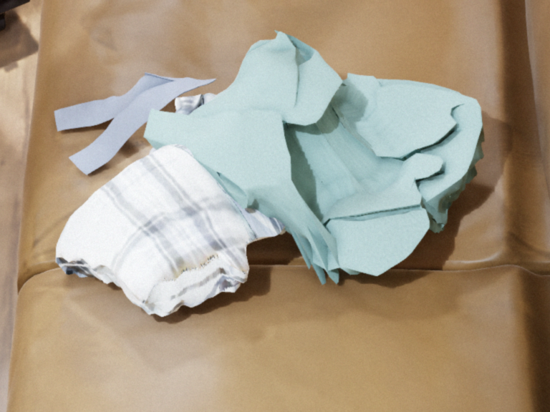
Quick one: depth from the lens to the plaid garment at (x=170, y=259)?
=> ~2.29 meters
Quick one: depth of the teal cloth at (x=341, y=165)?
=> ~2.40 meters
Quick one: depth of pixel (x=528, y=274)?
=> ~2.41 meters
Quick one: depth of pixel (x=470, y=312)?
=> ~2.37 meters
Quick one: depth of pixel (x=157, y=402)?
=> ~2.26 meters
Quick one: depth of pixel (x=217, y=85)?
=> ~2.55 meters
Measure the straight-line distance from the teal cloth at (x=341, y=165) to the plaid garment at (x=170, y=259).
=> ~0.22 meters
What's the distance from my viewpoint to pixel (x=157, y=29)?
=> ~2.60 meters
